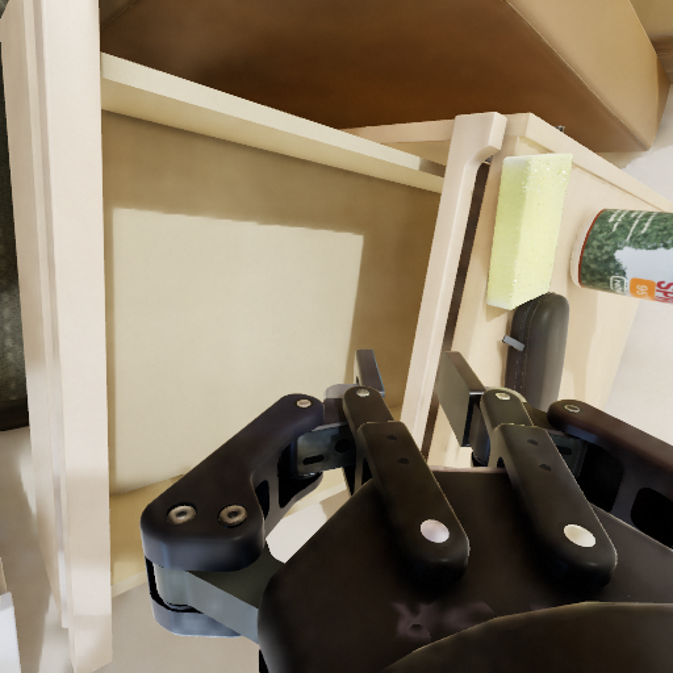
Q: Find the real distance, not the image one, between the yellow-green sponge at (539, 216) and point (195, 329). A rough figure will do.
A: 30 cm
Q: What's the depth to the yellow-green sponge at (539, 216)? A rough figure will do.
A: 32 cm
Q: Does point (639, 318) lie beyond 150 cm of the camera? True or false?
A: false
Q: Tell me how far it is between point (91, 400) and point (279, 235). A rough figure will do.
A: 24 cm
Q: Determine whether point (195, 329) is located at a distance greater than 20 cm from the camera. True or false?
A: true
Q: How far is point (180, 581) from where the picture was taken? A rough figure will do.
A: 8 cm
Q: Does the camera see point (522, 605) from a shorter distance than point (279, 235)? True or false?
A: true
